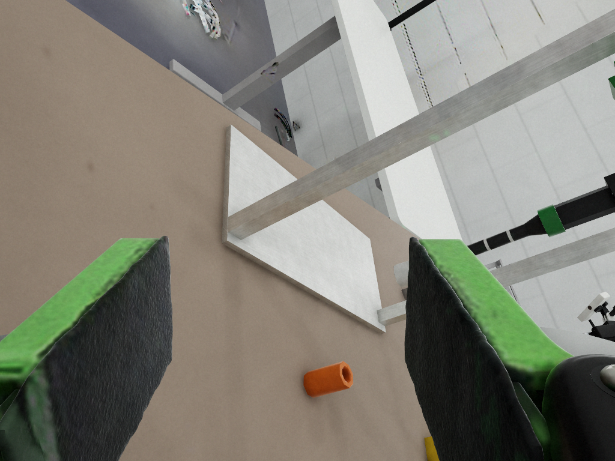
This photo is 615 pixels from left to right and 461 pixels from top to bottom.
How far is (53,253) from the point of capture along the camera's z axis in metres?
0.33

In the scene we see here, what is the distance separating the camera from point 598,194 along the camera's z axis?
0.44 metres

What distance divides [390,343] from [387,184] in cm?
59.8

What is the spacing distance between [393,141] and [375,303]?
37.3 centimetres

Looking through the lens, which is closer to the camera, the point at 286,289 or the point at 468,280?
the point at 468,280

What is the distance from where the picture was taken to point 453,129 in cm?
39.1

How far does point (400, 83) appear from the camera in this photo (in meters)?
1.94

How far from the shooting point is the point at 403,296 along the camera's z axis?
2.833 feet

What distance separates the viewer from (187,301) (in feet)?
1.37

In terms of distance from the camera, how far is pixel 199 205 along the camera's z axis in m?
0.48

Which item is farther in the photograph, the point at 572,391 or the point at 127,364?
the point at 127,364

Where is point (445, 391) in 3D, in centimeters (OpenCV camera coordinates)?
(1.7, 2.0, 6.0)

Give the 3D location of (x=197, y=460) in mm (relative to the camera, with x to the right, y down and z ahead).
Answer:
(-83, 175, 363)

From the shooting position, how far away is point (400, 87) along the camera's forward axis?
6.201 ft

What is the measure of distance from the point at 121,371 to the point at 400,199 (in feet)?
4.11

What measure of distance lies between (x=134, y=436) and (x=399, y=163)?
120.9cm

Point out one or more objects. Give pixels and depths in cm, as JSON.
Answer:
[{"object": "stand", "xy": [286, 209], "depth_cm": 46.6}]

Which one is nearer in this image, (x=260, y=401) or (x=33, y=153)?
(x=33, y=153)
